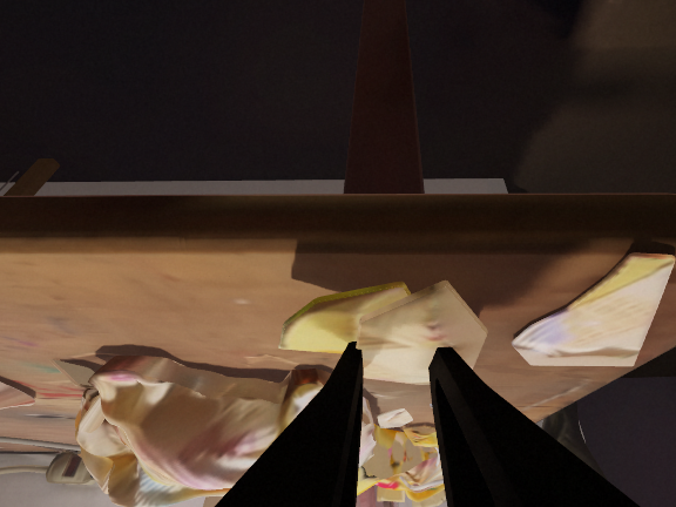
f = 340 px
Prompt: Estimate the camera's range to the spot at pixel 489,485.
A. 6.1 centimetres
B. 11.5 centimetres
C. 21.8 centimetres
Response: A

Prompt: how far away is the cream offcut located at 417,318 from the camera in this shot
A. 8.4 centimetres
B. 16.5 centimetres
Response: A

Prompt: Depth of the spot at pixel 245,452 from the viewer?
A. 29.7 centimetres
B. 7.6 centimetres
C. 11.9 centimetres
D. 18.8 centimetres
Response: D

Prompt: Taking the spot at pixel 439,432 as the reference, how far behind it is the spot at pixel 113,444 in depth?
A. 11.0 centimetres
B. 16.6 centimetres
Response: A

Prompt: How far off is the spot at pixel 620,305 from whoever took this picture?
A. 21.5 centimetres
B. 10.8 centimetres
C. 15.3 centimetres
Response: B

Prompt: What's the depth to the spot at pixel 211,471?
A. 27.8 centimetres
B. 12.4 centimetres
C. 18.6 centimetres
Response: C

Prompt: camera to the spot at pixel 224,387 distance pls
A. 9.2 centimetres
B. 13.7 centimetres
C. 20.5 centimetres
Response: C

